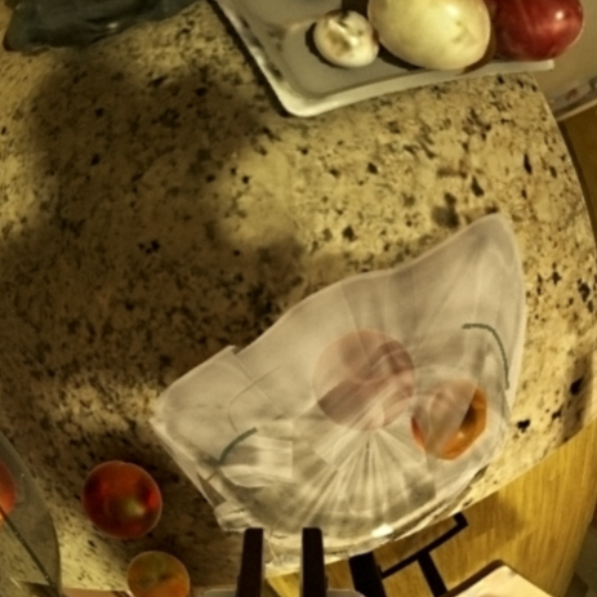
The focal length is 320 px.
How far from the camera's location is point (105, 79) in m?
0.190

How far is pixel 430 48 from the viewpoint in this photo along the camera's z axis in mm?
148

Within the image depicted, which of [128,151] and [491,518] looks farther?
[491,518]

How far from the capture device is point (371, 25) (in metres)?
0.162

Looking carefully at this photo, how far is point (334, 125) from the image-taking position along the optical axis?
0.204 metres

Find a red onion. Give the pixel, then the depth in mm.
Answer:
(515,34), 141 mm

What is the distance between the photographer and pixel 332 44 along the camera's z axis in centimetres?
16.8

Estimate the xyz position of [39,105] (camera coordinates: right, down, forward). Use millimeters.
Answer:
(-229, -180, 186)

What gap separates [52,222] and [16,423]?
194 millimetres

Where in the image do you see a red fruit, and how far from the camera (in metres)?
(121, 490), 0.169 metres

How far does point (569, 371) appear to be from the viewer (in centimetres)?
23.1

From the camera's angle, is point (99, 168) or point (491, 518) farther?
point (491, 518)

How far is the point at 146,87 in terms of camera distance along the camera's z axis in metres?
0.193

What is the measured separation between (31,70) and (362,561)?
3.472 ft

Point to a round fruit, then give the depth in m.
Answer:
(157,573), 0.183 m

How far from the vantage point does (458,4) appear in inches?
4.61

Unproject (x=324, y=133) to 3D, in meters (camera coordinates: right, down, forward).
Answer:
(0.018, -0.115, 0.204)

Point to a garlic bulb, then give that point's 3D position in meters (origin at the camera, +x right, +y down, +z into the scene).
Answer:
[361, 43], at (0.043, -0.169, 0.164)

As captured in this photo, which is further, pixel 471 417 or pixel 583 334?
pixel 583 334

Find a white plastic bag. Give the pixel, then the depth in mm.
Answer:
[315,415], 154 mm

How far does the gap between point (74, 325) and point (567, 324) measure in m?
0.423

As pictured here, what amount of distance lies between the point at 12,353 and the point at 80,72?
0.255 m
